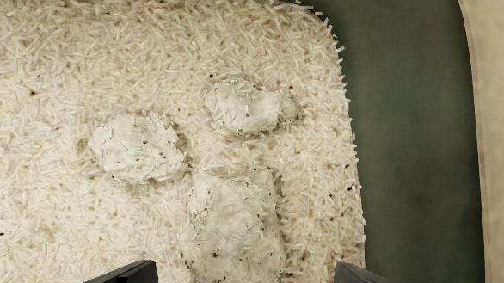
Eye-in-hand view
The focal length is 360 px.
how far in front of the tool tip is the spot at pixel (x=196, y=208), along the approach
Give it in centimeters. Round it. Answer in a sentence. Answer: Along the tool axis, the spot at pixel (x=196, y=208) sits beyond the tool tip by 3 cm.
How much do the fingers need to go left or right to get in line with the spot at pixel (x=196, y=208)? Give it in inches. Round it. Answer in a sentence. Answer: Relative to the jaws, the side-to-side position of the spot at pixel (x=196, y=208) is 1 in to the left.
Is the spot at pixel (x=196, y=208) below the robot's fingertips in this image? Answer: No.
